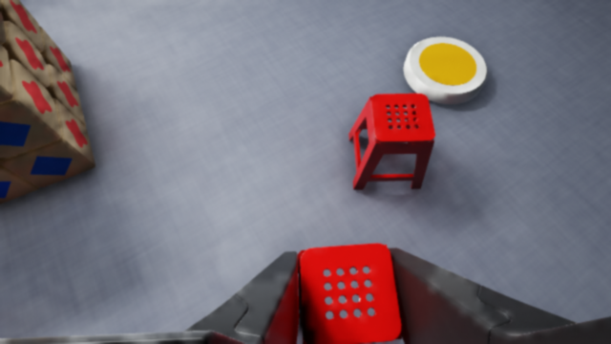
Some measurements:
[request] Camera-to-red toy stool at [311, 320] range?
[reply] 8.6 cm
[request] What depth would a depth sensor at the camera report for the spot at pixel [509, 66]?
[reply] 21.7 cm
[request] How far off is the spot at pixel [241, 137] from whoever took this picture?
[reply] 19.2 cm
